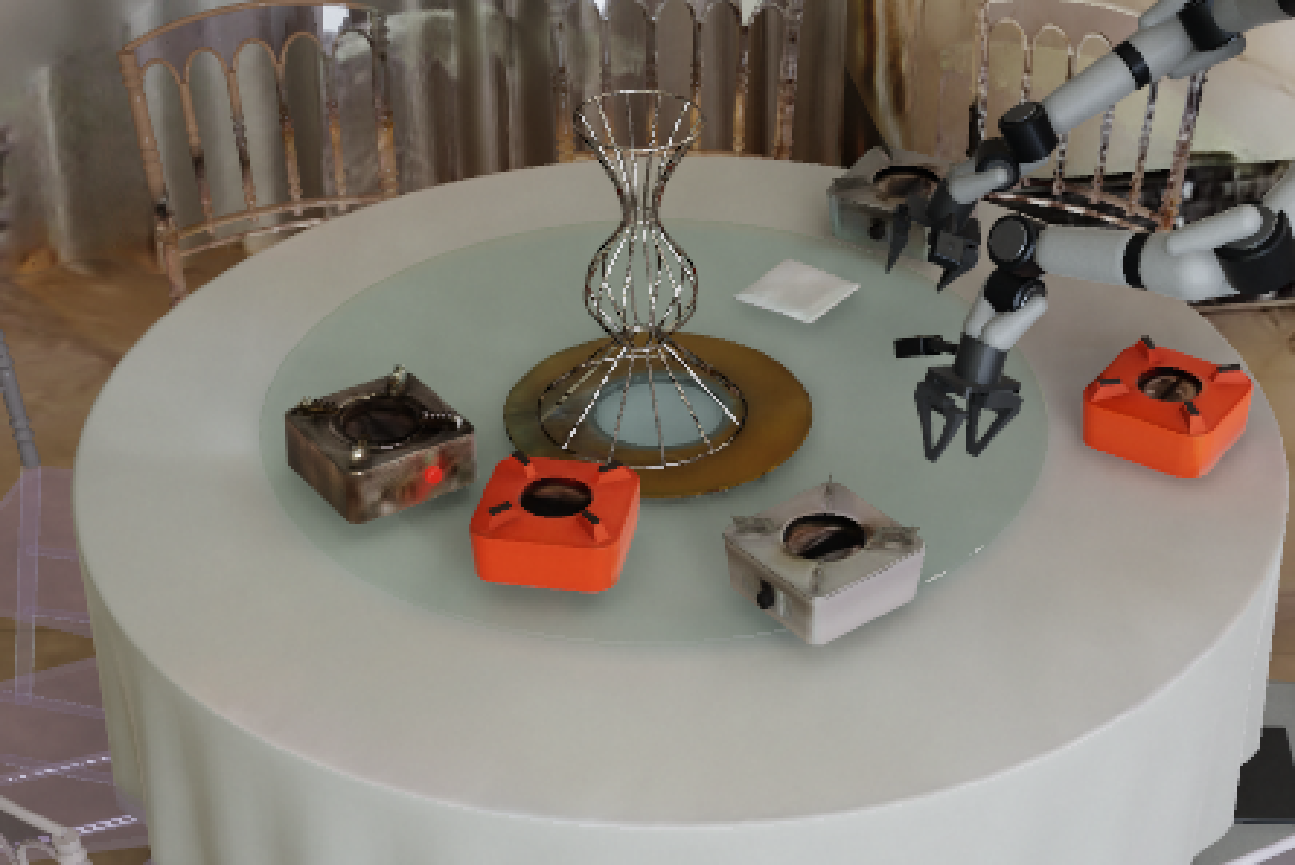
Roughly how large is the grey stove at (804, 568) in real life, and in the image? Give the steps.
True size ≈ 19.8 cm
Edges: (742, 594), (905, 527)
Apparent size = sqrt((905 - 742)^2 + (594 - 527)^2) = 176 px
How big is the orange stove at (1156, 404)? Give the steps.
True size ≈ 20.1 cm
Edges: (1091, 383), (1242, 432)
Apparent size = sqrt((1242 - 1091)^2 + (432 - 383)^2) = 159 px
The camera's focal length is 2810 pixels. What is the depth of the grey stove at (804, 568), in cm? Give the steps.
Distance = focal length * true size / apparent size = 2810 * 19.8 / 176 = 316.1 cm
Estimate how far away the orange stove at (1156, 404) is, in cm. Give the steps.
Distance = focal length * true size / apparent size = 2810 * 20.1 / 159 = 355.2 cm
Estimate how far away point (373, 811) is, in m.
2.899
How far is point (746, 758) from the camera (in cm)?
294.0
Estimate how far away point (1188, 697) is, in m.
3.124
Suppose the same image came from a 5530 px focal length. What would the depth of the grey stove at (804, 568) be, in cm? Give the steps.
Distance = focal length * true size / apparent size = 5530 * 19.8 / 176 = 622.1 cm
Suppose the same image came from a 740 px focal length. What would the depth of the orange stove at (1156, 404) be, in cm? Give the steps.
Distance = focal length * true size / apparent size = 740 * 20.1 / 159 = 93.5 cm
